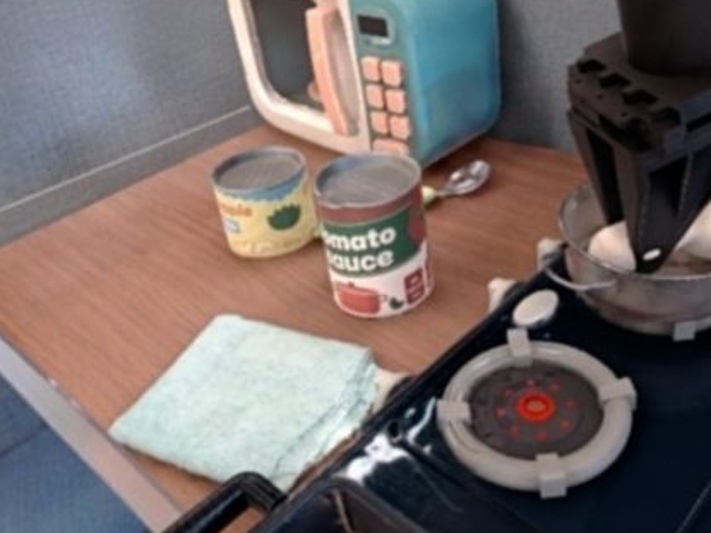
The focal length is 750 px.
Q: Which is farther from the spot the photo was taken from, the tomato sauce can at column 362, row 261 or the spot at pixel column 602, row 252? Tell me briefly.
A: The tomato sauce can at column 362, row 261 is more distant.
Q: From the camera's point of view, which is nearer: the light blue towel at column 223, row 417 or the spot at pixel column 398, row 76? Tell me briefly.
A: It looks like the light blue towel at column 223, row 417 is nearer.
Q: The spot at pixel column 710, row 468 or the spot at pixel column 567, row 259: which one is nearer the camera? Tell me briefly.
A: Going with the spot at pixel column 710, row 468.
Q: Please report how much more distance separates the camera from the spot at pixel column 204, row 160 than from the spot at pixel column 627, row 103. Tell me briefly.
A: Close to 40.0 cm.
